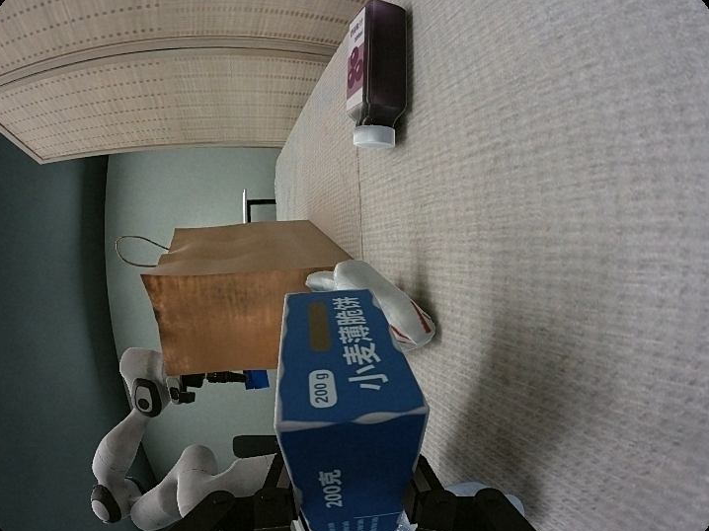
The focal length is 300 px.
Tell me the distance from the camera to the spot at x=569, y=175. No need to be exact. Tell me briefly. Answer: 13 centimetres from the camera.
how far is it the spot at x=569, y=175 to the spot at x=315, y=300
No need to be exact. Tell me briefly. Answer: Roughly 15 centimetres in a straight line.
How far is the dark purple bottle near x=374, y=25 from me, looking through this camera? No need to be exact. Tell me briefly. Answer: It's about 23 centimetres away.
